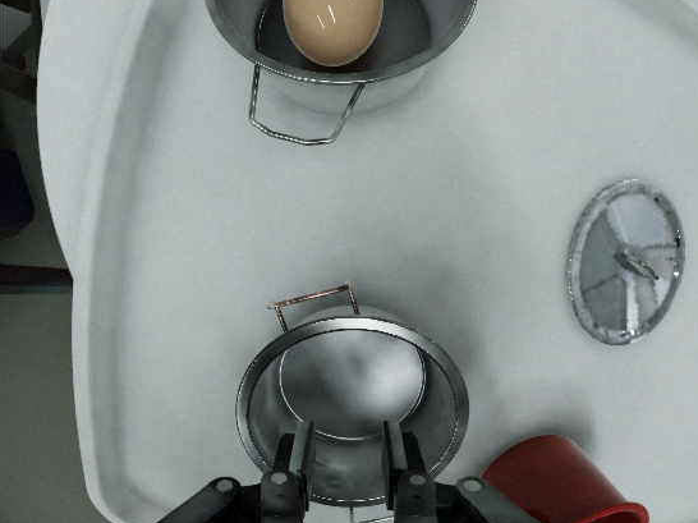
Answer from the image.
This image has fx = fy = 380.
Between point (85, 288) and point (184, 398), what's closest to the camera? Use a full sentence. Of point (85, 288) and point (184, 398), nearest the camera position is point (85, 288).
From this vantage point, how far off is point (494, 308)? Tell me briefly. The camera sees point (494, 308) at a depth of 191 mm.
What's the z-distance of the pot lid seen at (637, 273) from the camera? Use a full sentence. From the viewpoint of this photo, the pot lid seen at (637, 273) is 186 mm away.
Let me know the depth of point (347, 367). Tell me briefly. The distance from the camera to point (347, 367) is 195 mm.
Camera distance of point (151, 203)? Use a full sentence. From the viewpoint of this photo, point (151, 203) is 181 mm away.
i need the depth for point (129, 152)
Tell me briefly. The depth at point (129, 152) is 165 mm.
Please tell me the depth of point (510, 47) as seen from the camera. Tell me briefly. Point (510, 47) has a depth from the camera of 168 mm.
